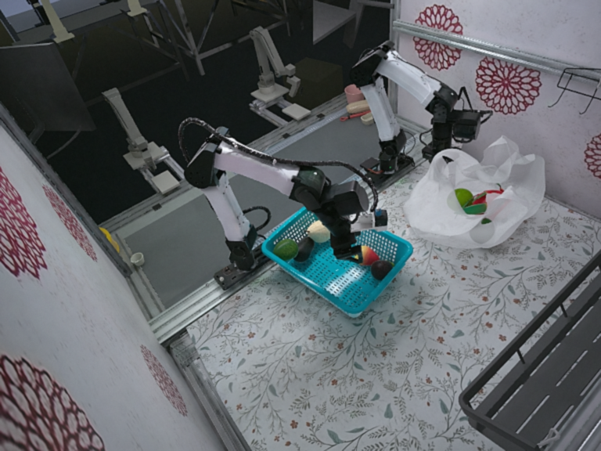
1. distance from camera to the spot at x=577, y=146 (meters)?
1.100 metres.
2. What's the distance between the turquoise plastic basket at x=404, y=249 and the spot at x=117, y=290 (meters)?
0.739 metres.
3. Depth comparison between the spot at x=253, y=341 and the spot at x=271, y=158: which is farther?
The spot at x=253, y=341.
4. So how far away from us is the white plastic bag at x=438, y=218 in this picture (meters)?
0.986 metres.
5. depth of the spot at x=555, y=306
In meters, please.
0.560 metres.
